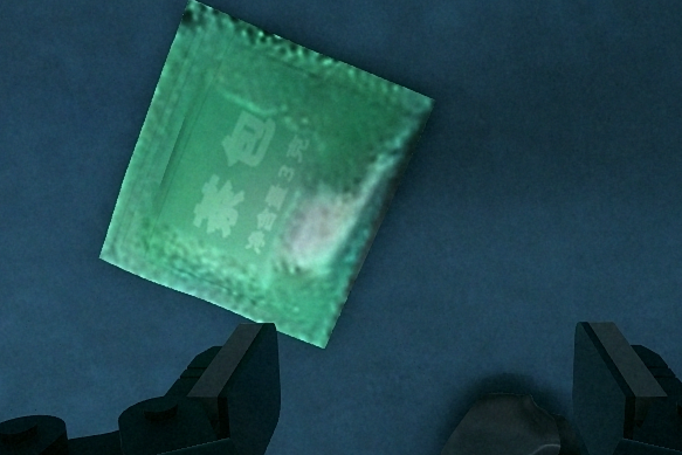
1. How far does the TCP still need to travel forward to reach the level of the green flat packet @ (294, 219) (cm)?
9.7 centimetres
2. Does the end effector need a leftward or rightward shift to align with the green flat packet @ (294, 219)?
Left
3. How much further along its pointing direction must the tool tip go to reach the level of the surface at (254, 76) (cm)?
10.2 centimetres
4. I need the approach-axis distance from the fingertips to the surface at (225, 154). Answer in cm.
9.8 centimetres
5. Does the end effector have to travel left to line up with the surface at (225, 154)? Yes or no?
Yes
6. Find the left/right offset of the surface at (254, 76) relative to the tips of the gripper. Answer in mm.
Left: 56 millimetres
